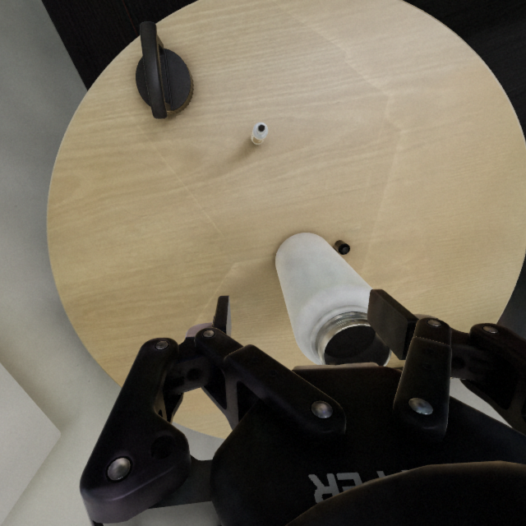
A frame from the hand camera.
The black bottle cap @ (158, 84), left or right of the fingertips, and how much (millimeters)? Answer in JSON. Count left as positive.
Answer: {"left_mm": 124}
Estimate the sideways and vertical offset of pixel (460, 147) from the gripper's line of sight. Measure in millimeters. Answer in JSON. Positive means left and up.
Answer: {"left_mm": -272, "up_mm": 108}
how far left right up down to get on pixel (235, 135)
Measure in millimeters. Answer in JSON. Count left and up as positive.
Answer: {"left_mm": 41, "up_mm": 124}
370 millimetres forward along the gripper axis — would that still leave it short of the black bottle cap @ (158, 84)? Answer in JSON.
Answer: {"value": false}
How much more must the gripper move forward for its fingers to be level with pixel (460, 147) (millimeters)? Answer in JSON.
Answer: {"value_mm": 252}
